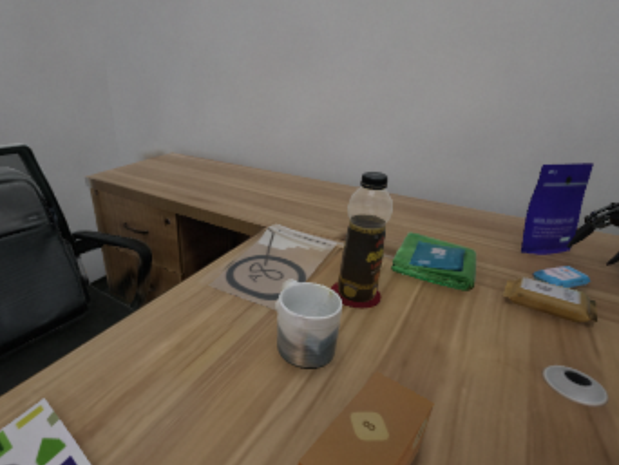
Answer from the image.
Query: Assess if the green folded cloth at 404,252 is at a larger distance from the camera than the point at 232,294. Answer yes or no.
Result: Yes
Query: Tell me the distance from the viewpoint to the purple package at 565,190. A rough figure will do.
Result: 0.96 meters
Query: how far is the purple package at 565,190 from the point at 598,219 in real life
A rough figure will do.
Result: 0.10 meters
